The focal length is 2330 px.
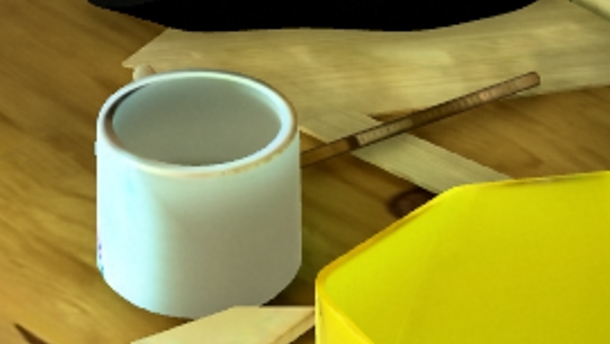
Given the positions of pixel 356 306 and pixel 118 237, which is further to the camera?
pixel 118 237

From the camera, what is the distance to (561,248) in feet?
3.22

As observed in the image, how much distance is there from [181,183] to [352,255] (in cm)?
16.4

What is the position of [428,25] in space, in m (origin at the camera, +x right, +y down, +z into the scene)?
(0.070, -0.083, 1.325)

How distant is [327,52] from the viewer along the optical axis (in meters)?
1.31

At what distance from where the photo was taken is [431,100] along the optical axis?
126.6cm

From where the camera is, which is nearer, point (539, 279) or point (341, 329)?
point (341, 329)

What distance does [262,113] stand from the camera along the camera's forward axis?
3.702 ft

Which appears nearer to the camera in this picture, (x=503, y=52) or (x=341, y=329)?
(x=341, y=329)

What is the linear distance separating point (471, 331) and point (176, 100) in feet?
0.74

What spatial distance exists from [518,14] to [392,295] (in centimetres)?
42.5

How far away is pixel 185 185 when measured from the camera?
41.78 inches

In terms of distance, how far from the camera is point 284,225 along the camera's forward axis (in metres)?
1.10

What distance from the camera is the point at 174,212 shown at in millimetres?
1069

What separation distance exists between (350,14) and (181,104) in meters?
0.20

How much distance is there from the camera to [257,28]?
4.340 ft

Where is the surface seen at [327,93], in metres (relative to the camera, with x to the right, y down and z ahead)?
(0.012, -0.043, 1.270)
